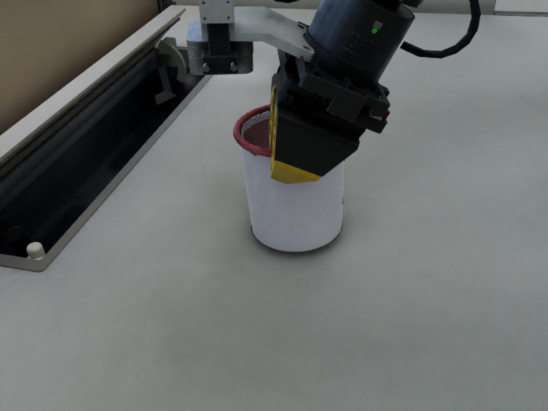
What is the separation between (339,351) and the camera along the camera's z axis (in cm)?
39.6

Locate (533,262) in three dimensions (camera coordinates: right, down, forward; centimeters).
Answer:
(20.4, 4.5, 45.7)

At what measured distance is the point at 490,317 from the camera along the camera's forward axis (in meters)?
0.414

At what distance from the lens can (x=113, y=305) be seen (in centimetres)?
44.4

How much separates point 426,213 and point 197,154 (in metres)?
0.250

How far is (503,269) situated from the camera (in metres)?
0.452

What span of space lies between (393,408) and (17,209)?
19.47 inches

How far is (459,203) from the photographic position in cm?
52.6

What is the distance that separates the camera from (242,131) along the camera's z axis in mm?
458

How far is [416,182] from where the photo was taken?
21.90 inches

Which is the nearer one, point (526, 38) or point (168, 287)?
point (168, 287)

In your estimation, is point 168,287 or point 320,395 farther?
point 168,287

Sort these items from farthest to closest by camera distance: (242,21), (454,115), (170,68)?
(170,68) > (454,115) > (242,21)

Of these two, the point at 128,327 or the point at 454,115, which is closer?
the point at 128,327

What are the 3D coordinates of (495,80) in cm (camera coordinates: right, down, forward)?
(27.9, -15.7, 72.9)

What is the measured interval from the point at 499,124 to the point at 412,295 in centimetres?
29.4

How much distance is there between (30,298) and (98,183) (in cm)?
35.0

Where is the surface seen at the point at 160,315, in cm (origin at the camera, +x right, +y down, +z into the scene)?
(-8.4, 8.2, 43.2)

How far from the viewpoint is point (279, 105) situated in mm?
373

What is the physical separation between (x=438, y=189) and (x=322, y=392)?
0.252 m

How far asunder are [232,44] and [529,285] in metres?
0.282

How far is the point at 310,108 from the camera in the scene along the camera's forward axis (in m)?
0.381

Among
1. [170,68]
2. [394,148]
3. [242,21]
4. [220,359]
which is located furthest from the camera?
[170,68]
